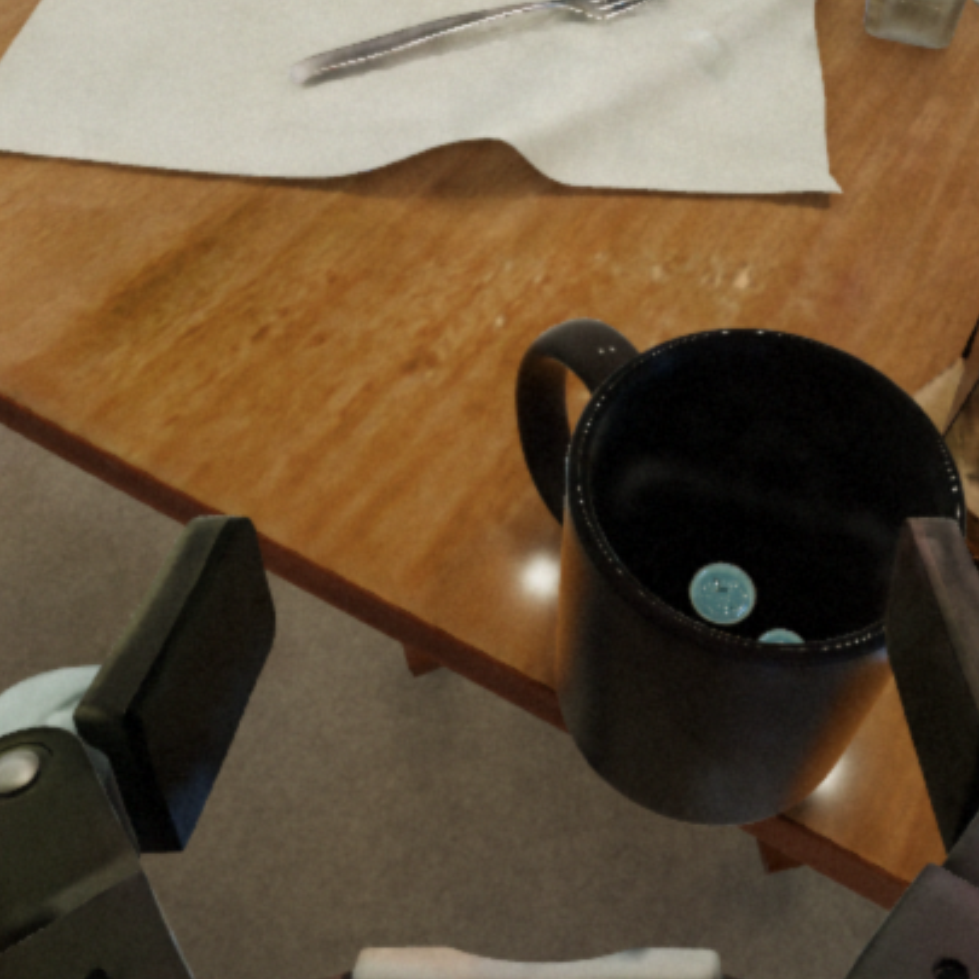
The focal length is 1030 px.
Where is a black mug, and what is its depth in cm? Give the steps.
Pixel: (796, 504)
Opposite edges: (721, 328), (792, 807)
Apparent span = √((792 - 721)² + (807 - 328)²) = 484 px
Physical span ≈ 11.5 cm
Depth = focal length · physical span / apparent span = 1030 · 11.5 / 484 = 24.5 cm
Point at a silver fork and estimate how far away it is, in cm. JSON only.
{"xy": [356, 54], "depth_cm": 43.1}
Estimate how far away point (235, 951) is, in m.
0.931
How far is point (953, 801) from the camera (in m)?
0.113
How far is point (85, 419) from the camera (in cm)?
31.8
